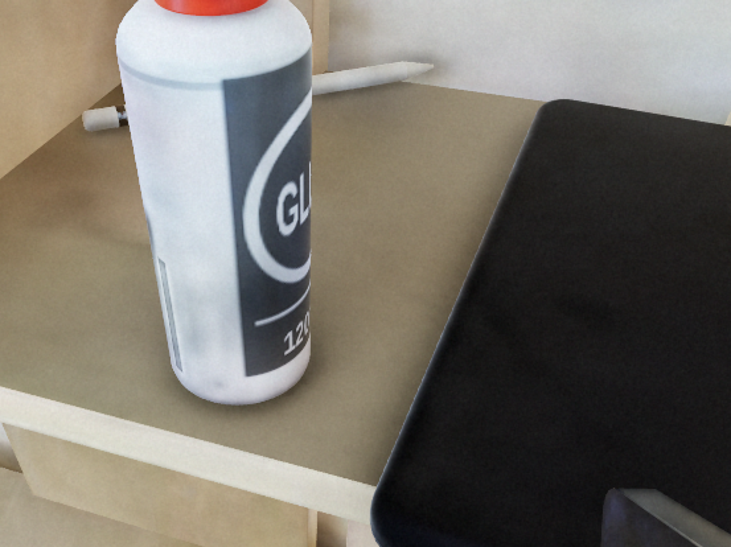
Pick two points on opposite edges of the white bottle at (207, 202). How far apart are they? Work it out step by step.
Physical size ≈ 4.0 cm
Opposite edges: (143, 202), (310, 202)
Size in pixels = 310 − 143 = 167 px
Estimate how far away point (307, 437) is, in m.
0.203
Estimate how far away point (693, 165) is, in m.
0.287
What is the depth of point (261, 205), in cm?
16.7
